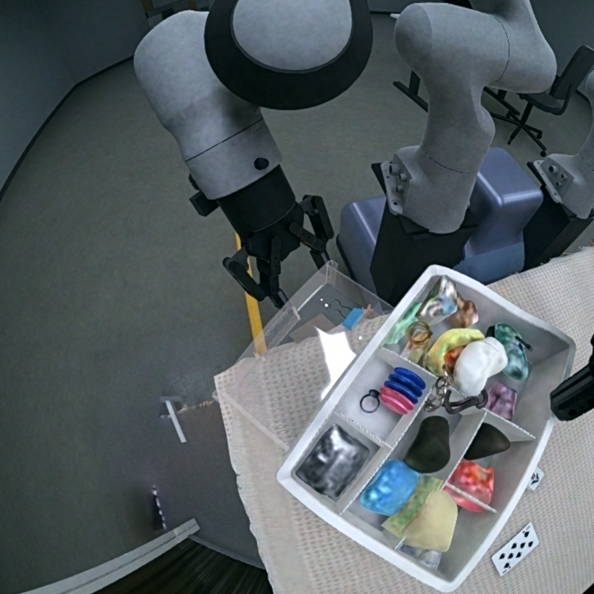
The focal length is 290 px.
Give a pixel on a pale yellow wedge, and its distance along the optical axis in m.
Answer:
(425, 536), 0.127 m

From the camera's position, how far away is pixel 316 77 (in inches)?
5.11

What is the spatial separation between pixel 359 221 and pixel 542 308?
2.153ft

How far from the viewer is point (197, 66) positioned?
0.175 meters

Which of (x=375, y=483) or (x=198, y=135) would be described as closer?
(x=375, y=483)

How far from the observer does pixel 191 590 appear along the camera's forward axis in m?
0.462

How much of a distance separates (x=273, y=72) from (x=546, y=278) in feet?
2.019

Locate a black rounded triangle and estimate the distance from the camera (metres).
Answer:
[497, 440], 0.151 metres

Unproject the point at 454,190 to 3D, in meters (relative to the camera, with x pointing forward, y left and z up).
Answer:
(0.419, -0.262, 0.178)

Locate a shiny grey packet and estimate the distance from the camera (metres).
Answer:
[341,462], 0.184 metres

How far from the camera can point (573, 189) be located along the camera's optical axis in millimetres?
473

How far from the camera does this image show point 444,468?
0.534 feet

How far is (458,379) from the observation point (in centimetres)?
17.4

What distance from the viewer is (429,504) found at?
0.447 feet

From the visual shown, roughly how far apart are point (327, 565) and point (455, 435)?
0.961 feet

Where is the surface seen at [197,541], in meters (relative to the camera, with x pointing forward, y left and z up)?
(0.754, 0.358, -0.875)

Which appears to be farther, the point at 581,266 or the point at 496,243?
the point at 496,243

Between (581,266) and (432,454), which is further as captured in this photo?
(581,266)

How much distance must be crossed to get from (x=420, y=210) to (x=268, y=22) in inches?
17.78

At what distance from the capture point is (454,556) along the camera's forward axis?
123mm
